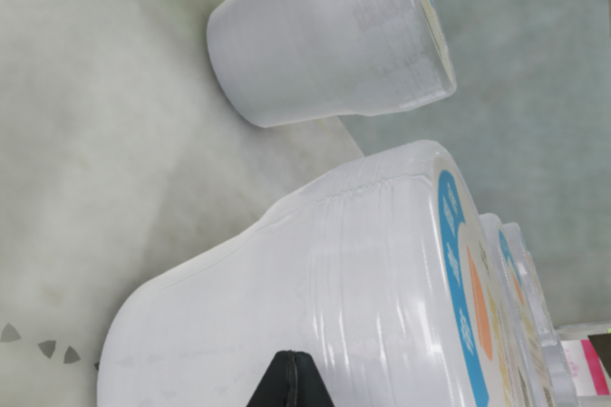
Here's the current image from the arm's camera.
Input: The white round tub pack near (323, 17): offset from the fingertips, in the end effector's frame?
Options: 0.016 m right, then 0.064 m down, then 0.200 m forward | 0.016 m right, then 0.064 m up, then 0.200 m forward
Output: 0.016 m right, then 0.064 m up, then 0.200 m forward
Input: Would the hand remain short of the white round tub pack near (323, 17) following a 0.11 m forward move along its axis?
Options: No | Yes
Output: Yes
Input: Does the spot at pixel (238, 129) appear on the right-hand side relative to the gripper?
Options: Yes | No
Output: No
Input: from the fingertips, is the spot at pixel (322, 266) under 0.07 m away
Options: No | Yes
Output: Yes
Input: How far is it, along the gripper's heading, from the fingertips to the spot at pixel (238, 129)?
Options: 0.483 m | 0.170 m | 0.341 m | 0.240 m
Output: 0.240 m
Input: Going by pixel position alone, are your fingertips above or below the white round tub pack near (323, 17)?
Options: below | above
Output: below
